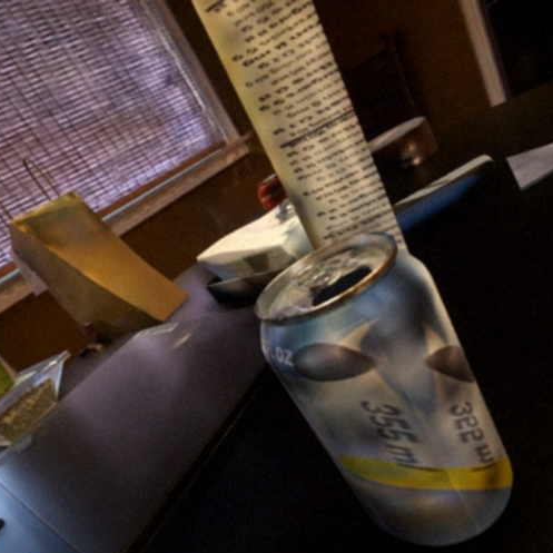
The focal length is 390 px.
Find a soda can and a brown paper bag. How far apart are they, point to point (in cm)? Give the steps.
Soda can: pixel (373, 337), depth ~ 11.4 cm
Brown paper bag: pixel (49, 239), depth ~ 63.5 cm
Difference in the image plane ~ 39.3 cm
Depth difference = 63.5 - 11.4 = 52.1 cm
Straight-line distance = sqrt(difference in the image plane**2 + depth difference**2) = sqrt(39.3**2 + 52.1**2) = 65.3 cm
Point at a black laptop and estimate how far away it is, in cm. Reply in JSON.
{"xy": [156, 450], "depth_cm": 29.8}
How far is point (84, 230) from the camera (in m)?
0.67
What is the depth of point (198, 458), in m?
0.26
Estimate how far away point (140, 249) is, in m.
1.60
